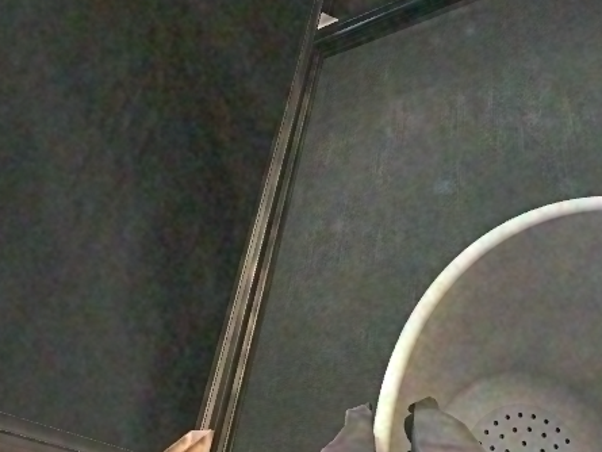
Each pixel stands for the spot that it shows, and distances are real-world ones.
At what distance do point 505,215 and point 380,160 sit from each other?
13.1cm

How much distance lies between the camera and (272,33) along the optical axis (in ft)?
1.983

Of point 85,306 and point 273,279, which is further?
point 273,279

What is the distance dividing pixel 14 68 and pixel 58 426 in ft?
0.723

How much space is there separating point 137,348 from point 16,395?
0.072 meters

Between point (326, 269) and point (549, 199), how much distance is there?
17.2 centimetres

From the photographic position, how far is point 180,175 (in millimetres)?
474

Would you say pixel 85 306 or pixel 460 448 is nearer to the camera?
pixel 460 448

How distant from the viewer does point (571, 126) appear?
0.381 meters

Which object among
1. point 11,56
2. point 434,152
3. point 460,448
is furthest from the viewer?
point 434,152

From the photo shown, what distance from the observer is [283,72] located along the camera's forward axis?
613 millimetres

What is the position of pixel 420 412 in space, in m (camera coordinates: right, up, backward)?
(0.026, -0.040, -0.129)

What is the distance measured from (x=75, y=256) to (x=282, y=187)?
0.186 meters

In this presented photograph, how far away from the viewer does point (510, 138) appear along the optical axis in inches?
16.05

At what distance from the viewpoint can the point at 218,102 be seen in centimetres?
53.0

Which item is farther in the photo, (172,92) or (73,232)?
(172,92)

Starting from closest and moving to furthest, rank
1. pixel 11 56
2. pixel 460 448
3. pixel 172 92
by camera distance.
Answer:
pixel 460 448
pixel 11 56
pixel 172 92

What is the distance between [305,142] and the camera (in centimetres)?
55.6

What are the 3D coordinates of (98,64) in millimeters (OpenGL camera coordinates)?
(-140, 114, -434)

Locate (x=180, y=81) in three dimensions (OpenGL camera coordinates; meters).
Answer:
(-0.095, 0.116, -0.488)

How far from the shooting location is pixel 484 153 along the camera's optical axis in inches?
16.36

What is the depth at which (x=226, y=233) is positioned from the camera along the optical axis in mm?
505

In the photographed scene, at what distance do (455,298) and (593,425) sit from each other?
11.1cm
